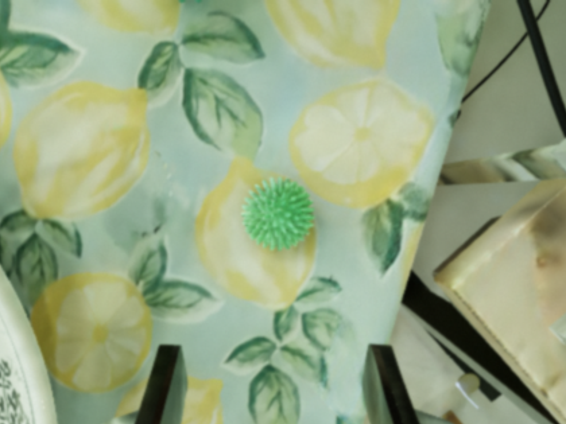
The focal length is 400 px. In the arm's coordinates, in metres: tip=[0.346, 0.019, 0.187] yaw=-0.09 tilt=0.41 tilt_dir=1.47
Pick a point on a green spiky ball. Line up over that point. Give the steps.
Green spiky ball: pixel (290, 203)
Going straight down, the gripper lands at: (272, 287)
Gap right in the image ≈ 0.008 m
Gap up in the image ≈ 0.051 m
Image right, in the arm's axes = (cos(yaw), sin(yaw)) = (cos(-0.09), sin(-0.09)) = (0.996, -0.090)
Image up, in the arm's axes = (-sin(yaw), cos(yaw)) = (0.090, 0.996)
Move = gap right × image right + gap up × image up = 0.008 × (0.996, -0.090) + 0.051 × (0.090, 0.996) = (0.013, 0.050) m
Goal = tip + move = (0.346, 0.019) + (0.013, 0.050) = (0.359, 0.069) m
Distance to move = √(0.013² + 0.050²) = 0.052 m
Lined up already (within 0.02 m)? 0.052 ≥ 0.02, so no
